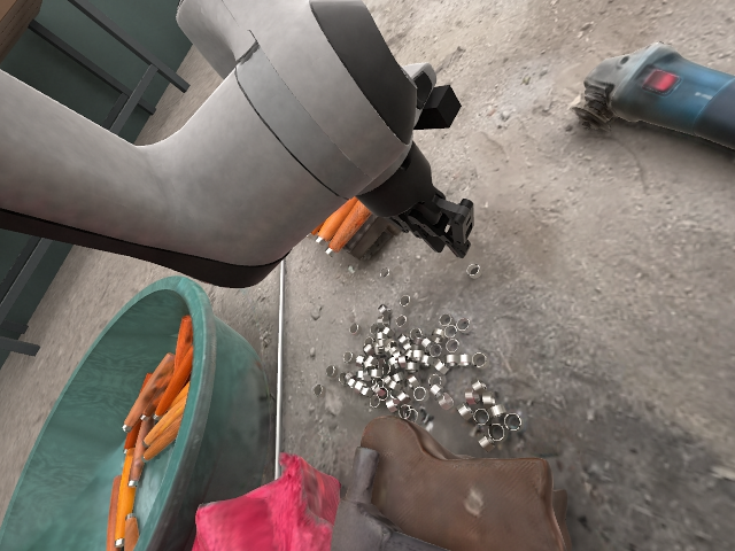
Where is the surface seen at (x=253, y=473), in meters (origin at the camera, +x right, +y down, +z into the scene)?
(-0.168, 0.291, 0.544)

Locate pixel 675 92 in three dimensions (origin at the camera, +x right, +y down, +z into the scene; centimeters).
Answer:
(30.9, -18.4, 37.9)

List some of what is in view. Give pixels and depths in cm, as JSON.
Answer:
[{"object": "finished handle", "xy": [126, 494], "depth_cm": 73.1}, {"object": "wooden rod", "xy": [146, 397], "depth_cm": 78.1}, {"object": "blue angle grinder", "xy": [698, 91], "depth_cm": 36.6}, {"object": "long rod", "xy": [278, 464], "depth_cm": 55.3}]

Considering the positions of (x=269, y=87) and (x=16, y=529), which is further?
(x=16, y=529)

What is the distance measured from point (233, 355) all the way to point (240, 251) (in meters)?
0.432

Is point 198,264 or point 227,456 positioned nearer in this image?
point 198,264

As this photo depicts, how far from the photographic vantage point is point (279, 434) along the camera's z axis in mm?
578

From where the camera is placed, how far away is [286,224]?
208 mm

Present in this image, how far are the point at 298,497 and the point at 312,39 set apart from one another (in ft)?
1.354

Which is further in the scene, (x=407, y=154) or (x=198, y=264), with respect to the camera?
(x=407, y=154)

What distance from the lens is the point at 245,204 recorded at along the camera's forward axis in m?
0.193

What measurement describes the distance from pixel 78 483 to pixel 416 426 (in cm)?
84.0

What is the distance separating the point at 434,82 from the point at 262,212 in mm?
224

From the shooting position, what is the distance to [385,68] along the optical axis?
0.586ft

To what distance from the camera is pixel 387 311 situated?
1.784ft

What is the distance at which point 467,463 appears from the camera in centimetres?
26.3

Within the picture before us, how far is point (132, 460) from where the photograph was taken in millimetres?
757

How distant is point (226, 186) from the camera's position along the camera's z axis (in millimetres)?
189
